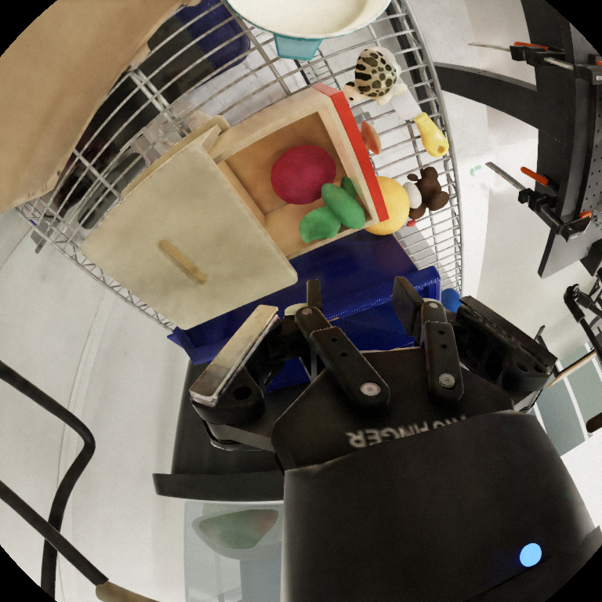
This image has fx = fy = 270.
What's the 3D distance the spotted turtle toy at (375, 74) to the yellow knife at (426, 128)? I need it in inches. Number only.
3.5

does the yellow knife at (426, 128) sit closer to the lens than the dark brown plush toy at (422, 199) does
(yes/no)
yes

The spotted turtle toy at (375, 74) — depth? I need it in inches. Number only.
6.5

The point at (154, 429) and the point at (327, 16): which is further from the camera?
point at (154, 429)

